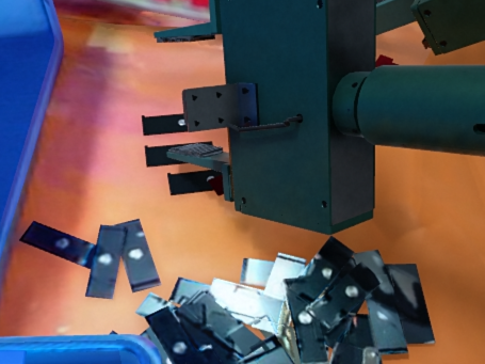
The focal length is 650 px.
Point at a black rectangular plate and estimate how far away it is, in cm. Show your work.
Position in the image: (362, 278)
Edge pixels: (334, 284), (354, 306)
Span in the image = sqrt((354 - 334)^2 + (306 - 284)^2) = 30 px
Actual span: about 2.1 cm
Distance = focal length * actual span / span in the image = 650 * 2.1 / 30 = 45.5 cm
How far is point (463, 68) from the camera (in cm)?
31.2
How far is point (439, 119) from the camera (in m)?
0.31
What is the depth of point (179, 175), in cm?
53.1
